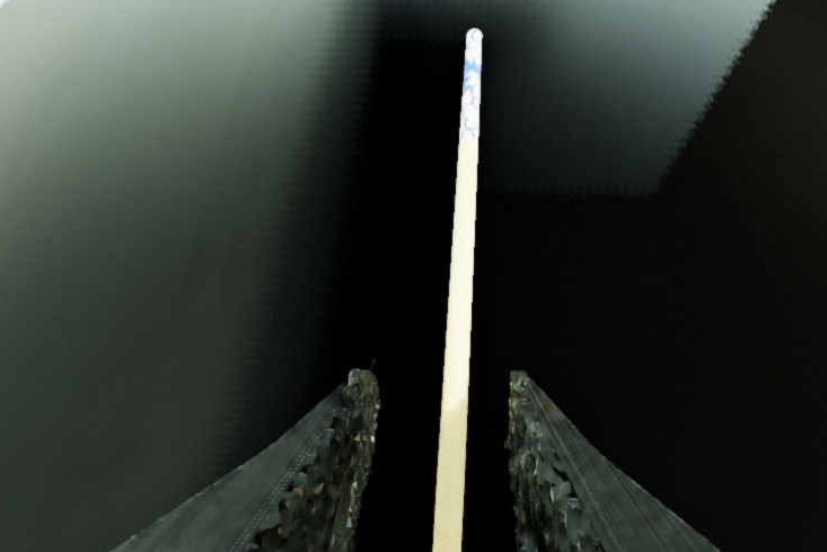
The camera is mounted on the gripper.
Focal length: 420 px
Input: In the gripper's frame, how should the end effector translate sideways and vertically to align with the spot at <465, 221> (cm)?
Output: 0.6 cm to the right / 2.5 cm up
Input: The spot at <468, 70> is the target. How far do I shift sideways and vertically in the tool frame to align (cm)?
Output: 0.8 cm to the right / 6.5 cm up
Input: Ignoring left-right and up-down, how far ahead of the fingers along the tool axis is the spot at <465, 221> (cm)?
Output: 4.8 cm
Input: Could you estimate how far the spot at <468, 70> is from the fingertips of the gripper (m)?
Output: 0.133 m
